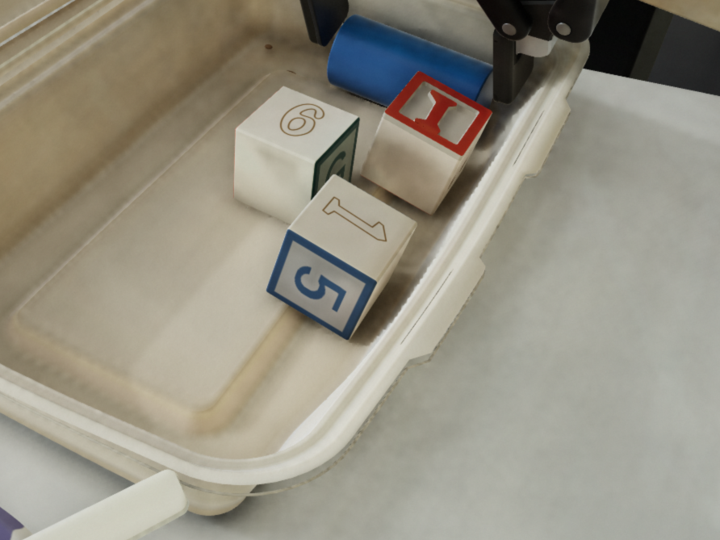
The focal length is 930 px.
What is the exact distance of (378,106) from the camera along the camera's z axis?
36.2 cm

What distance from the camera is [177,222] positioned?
0.30 meters

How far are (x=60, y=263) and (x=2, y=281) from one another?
0.02 m

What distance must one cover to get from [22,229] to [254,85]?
113 millimetres

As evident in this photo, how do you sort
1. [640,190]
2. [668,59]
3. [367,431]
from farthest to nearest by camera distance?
1. [668,59]
2. [640,190]
3. [367,431]

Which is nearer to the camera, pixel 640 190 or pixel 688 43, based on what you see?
pixel 640 190

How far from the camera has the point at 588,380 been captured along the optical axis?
287mm

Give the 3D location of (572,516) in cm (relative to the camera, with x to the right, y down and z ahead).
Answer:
(5.7, 6.7, 25.2)

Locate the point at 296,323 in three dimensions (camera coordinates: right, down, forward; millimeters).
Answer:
(-19, 16, 285)

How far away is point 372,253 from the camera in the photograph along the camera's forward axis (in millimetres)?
266

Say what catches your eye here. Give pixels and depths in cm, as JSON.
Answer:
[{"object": "cream spoon", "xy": [91, 537], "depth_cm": 18.2}, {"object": "wooden block", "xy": [273, 160], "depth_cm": 29.4}]

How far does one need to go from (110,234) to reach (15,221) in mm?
30

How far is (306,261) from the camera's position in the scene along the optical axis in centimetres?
26.7

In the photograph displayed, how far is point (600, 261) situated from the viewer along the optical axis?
12.82 inches

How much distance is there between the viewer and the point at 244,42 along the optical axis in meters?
0.39

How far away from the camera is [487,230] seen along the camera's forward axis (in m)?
0.26

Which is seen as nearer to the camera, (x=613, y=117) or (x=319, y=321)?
(x=319, y=321)

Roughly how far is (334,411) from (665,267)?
0.16 metres
